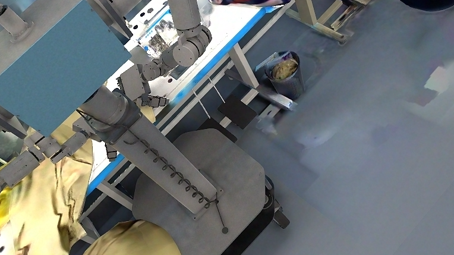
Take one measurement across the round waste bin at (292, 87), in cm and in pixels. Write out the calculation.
Real span ≈ 20.6 cm
Edge pixels: (273, 86), (299, 59)
Span in pixels = √((299 − 273)² + (86 − 59)²) = 37 px
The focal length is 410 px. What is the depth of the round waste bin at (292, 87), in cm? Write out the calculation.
Distance = focal length × real span / span in pixels = 410 × 20.6 / 37 = 228.3 cm
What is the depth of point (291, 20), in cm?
274.6
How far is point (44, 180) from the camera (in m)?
1.74
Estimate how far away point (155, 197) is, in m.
1.92
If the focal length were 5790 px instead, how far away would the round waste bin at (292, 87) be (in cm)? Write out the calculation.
Distance = focal length × real span / span in pixels = 5790 × 20.6 / 37 = 3223.6 cm
